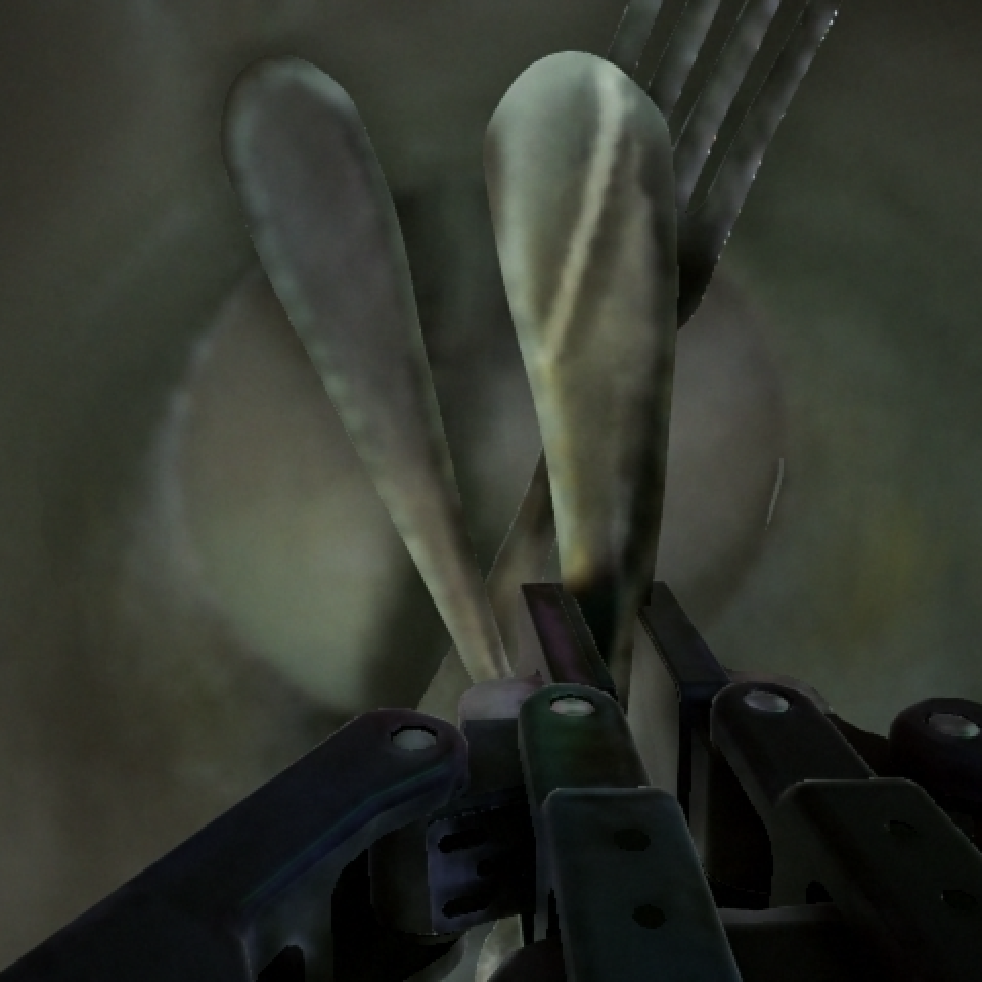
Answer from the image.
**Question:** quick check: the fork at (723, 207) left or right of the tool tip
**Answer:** right

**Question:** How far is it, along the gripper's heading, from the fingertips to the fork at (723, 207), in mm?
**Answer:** 14 mm

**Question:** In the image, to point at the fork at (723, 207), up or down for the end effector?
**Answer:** up

